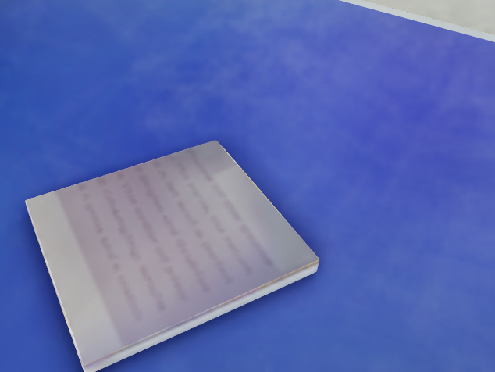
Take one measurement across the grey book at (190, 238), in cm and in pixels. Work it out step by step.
Physical size ≈ 19.1 cm
Opposite edges: (54, 287), (276, 208)
Size in pixels = √((276 − 54)² + (287 − 208)²) = 236 px
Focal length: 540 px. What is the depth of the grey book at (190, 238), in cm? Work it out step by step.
Distance = focal length × physical size ÷ size in pixels = 540 × 19.1 ÷ 236 = 43.7 cm
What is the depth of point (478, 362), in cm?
37.2
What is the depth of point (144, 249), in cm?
43.3
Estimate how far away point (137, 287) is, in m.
0.406
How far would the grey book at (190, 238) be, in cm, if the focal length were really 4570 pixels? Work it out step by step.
Distance = focal length × physical size ÷ size in pixels = 4570 × 19.1 ÷ 236 = 369.9 cm
